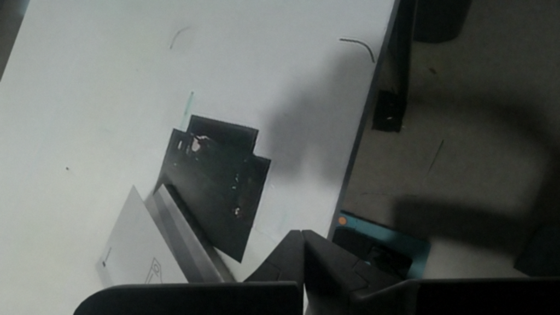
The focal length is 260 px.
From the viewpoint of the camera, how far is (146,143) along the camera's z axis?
1.199ft

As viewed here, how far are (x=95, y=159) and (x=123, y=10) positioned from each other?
25.3cm

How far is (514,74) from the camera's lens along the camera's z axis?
0.827 meters

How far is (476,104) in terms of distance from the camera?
0.855 meters

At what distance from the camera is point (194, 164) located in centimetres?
32.5

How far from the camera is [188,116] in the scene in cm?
34.3

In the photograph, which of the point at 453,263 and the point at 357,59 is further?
the point at 453,263

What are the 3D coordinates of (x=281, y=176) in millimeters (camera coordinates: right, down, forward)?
(1, 20, 276)

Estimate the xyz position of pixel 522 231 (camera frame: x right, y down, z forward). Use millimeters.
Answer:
(695, 211, 757)

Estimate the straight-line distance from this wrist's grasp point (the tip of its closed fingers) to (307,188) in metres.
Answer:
0.157

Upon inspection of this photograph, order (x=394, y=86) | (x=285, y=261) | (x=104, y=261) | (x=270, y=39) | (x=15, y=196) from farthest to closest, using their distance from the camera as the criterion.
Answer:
(x=394, y=86) → (x=15, y=196) → (x=104, y=261) → (x=270, y=39) → (x=285, y=261)

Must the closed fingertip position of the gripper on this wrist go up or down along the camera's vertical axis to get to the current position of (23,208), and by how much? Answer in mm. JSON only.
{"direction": "down", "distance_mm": 55}

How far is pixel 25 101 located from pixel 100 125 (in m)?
0.253

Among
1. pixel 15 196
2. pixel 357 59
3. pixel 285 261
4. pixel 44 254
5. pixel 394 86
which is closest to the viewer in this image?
pixel 285 261

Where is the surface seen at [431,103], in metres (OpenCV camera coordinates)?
(0.521, -0.187, 0.908)

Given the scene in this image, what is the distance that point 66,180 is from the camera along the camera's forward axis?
16.72 inches

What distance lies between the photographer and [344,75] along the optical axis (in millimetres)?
267

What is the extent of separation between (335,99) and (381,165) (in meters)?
0.743

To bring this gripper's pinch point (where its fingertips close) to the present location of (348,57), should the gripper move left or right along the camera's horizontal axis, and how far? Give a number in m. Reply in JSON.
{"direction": "right", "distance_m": 0.062}

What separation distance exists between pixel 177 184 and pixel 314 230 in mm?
183

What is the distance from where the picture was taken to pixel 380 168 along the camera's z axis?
938 mm

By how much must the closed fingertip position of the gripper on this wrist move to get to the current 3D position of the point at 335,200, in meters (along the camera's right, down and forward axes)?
(0.044, 0.006, 0.143)

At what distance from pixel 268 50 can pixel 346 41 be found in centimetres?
9.1

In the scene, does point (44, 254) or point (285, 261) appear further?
point (44, 254)

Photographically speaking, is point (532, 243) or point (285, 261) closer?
point (285, 261)

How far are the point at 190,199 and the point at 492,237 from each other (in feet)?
2.919

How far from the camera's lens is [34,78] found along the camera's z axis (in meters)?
0.525
